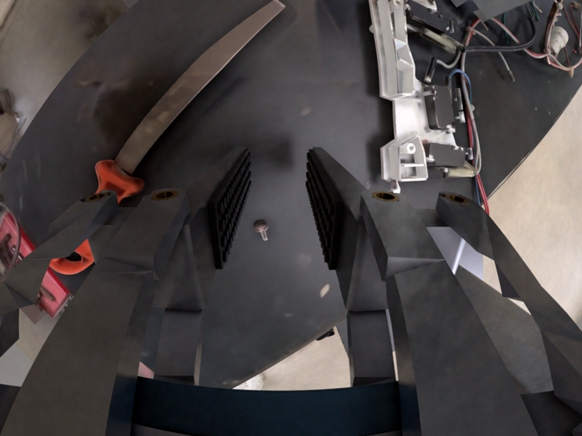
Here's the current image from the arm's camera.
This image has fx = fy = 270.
Say which is more distant from the camera: the surface at (477,294) or the door switch assembly at pixel (424,142). -> surface at (477,294)
i need the depth for the surface at (285,150)
Give it in cm. Leave out the unit. -> 16.5
Who's farther from the camera here, the surface at (225,54) or the surface at (218,295)? -> surface at (218,295)
The surface at (306,382) — depth? Give it in cm. Leave out the unit. -> 122.0
which is nearer, the surface at (207,222) or the surface at (400,82) -> surface at (207,222)
distance from the surface at (285,150) to the door switch assembly at pixel (424,142)? Give it in cm. Leave out the unit. -> 8.8
What is the distance between the surface at (218,295) and the surface at (225,54), measured point to point? Give it in cm. Leave out the unit. -> 15.9
